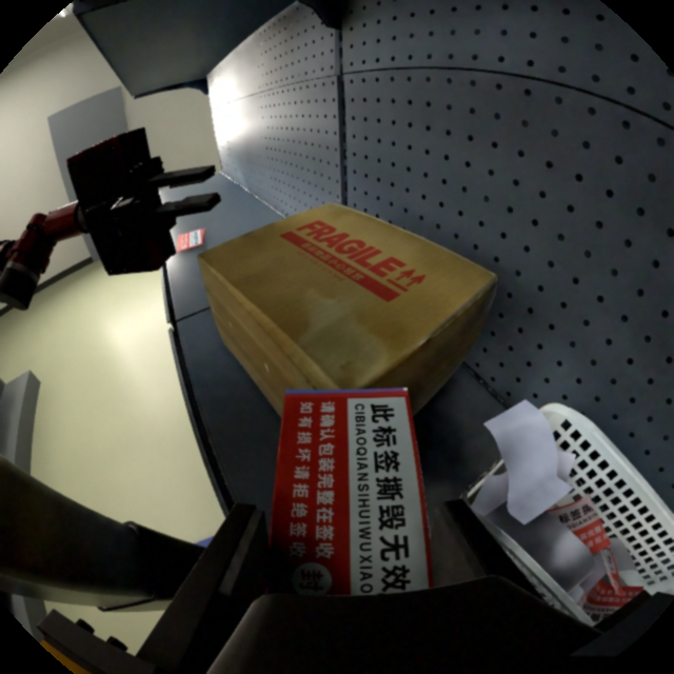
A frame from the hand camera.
Query: What depth does the camera see the brown cardboard box at (x=369, y=297) at (centimetres)? Just the number.
Result: 19.5
Query: What is the distance between the camera and the white plastic basket at (x=618, y=460) (centimetres)? Just the number.
Result: 13.2
Query: Camera distance of the point at (x=423, y=439) (centimetres)? Just the number.
Result: 25.1
Query: Give me the range from the camera to the white paper at (x=519, y=422). Answer in centimetres. Just the number.
Result: 18.1
Query: What is the distance between the brown cardboard box at (x=369, y=297) and the white paper at (x=519, y=422), measured point to point (centimetres)? Just the number.
Result: 14.4
Query: I'd like to know the distance between the point at (x=102, y=201) and the white plastic basket at (x=618, y=460). Answer in centimetres. Just the number.
Result: 50.2
Query: How far away from the viewer does the point at (x=225, y=246) sit (centimetres)? Just the number.
Result: 25.7
